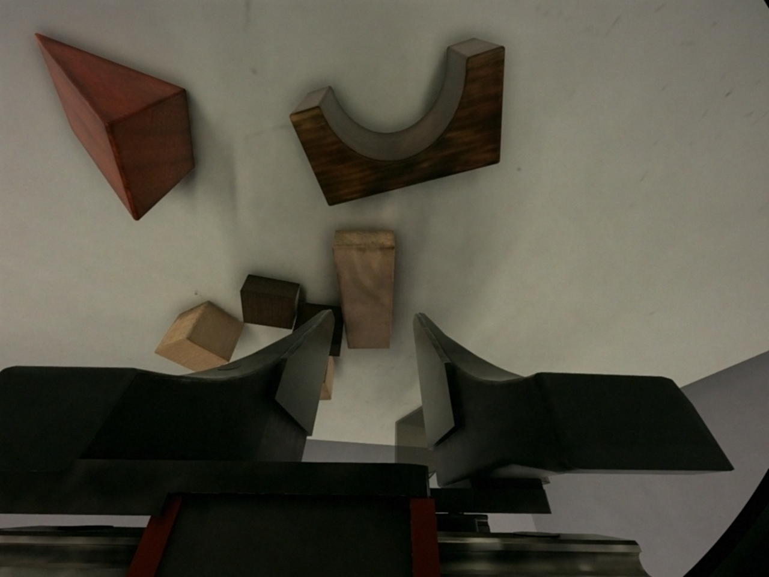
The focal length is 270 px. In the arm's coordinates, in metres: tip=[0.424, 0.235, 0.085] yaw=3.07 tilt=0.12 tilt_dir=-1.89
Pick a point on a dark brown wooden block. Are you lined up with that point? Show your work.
Dark brown wooden block: at (471, 79)
Going straight down, the gripper lands at: (372, 294)
Error right in the image ≈ 0.028 m
Error up in the image ≈ 0.100 m
Image right, in the arm's axes = (cos(yaw), sin(yaw)) = (cos(3.07), sin(3.07)) = (-0.997, 0.072)
Image up, in the arm's axes = (-sin(yaw), cos(yaw)) = (-0.072, -0.997)
Move = error right · image right + error up · image up = 0.028 · (-0.997, 0.072) + 0.100 · (-0.072, -0.997) = (-0.035, -0.098) m
New position = tip + move = (0.424, 0.235) + (-0.035, -0.098) = (0.389, 0.137) m
Length of the move = √((-0.035)² + (-0.098)²) = 0.104 m
Lined up (within 0.02 m)? 0.104 ≥ 0.02, so no
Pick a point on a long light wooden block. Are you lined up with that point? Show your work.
Long light wooden block: at (363, 270)
Going straight down, the gripper lands at: (372, 294)
Error right in the image ≈ -0.004 m
Error up in the image ≈ 0.019 m
Image right, in the arm's axes = (cos(yaw), sin(yaw)) = (cos(3.07), sin(3.07)) = (-0.997, 0.072)
Image up, in the arm's axes = (-sin(yaw), cos(yaw)) = (-0.072, -0.997)
Move = error right · image right + error up · image up = -0.004 · (-0.997, 0.072) + 0.019 · (-0.072, -0.997) = (0.003, -0.019) m
New position = tip + move = (0.424, 0.235) + (0.003, -0.019) = (0.427, 0.216) m
Length of the move = √(0.003² + (-0.019)²) = 0.019 m
Lined up (within 0.02 m)? 0.019 < 0.02, so yes
